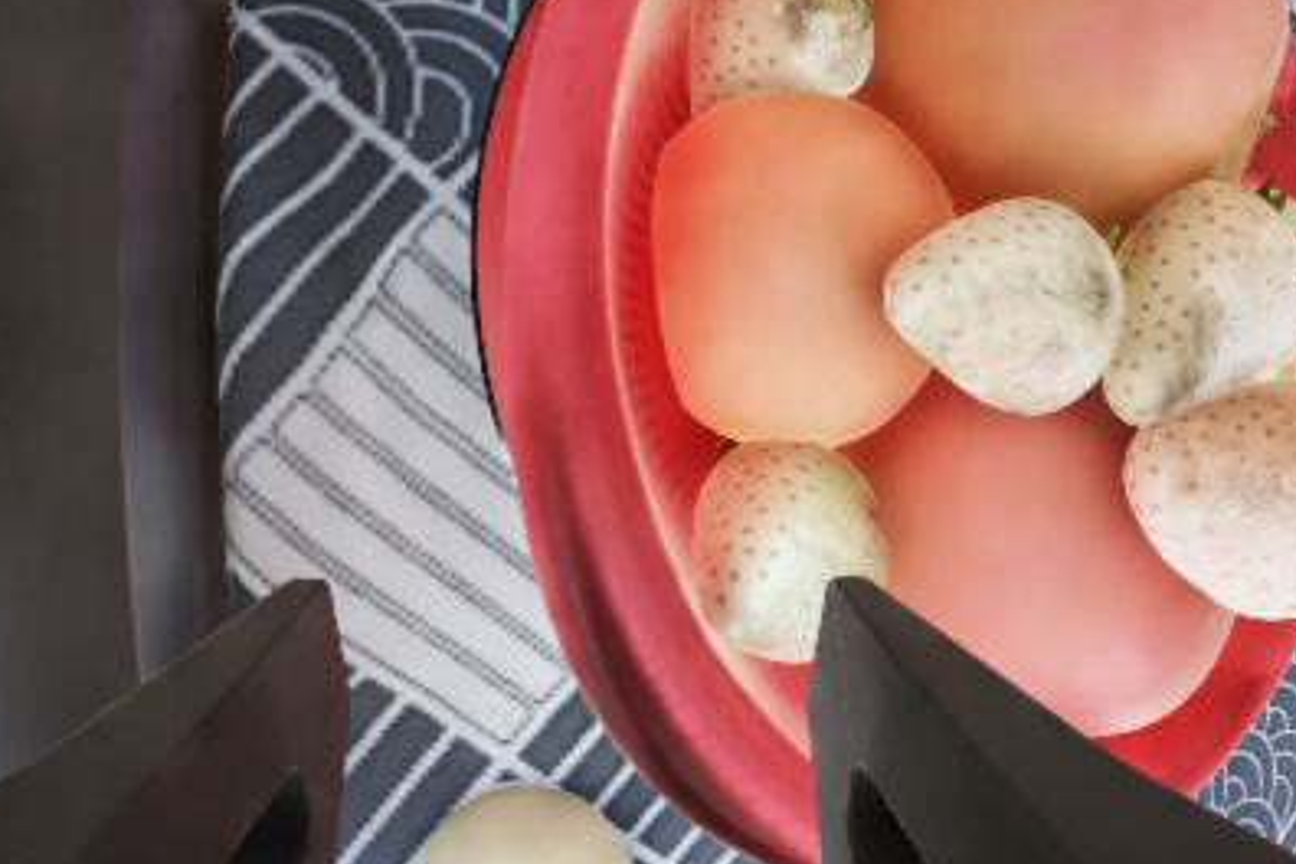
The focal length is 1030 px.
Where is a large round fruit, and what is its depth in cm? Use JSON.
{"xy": [1042, 37], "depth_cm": 11.4}
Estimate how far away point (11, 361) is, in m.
0.11
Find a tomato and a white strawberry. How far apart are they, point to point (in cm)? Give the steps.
Tomato: at (813, 335), depth ≈ 12.3 cm
White strawberry: at (754, 27), depth ≈ 13.1 cm
Gap across the image ≈ 4.3 cm
Depth gap = 13.1 − 12.3 = 0.8 cm
Total distance = √(gap across the image² + depth gap²) = √(4.3² + 0.8²) = 4.4 cm
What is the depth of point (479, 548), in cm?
18.9
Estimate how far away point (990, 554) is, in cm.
12.5
